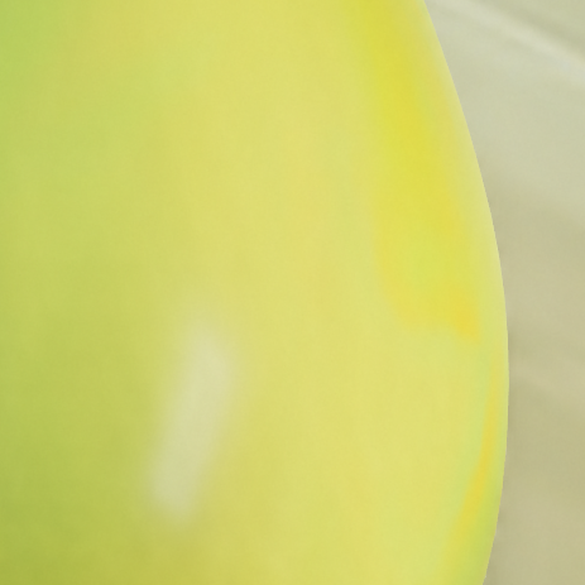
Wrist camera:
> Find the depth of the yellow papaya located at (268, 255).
~9.5 cm
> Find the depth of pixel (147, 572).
~8.9 cm
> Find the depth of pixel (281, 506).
~9.1 cm
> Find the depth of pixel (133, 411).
~8.9 cm
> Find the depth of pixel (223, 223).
~9.4 cm
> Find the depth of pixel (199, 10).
~10.3 cm
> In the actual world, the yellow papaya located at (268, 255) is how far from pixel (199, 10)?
~2.2 cm
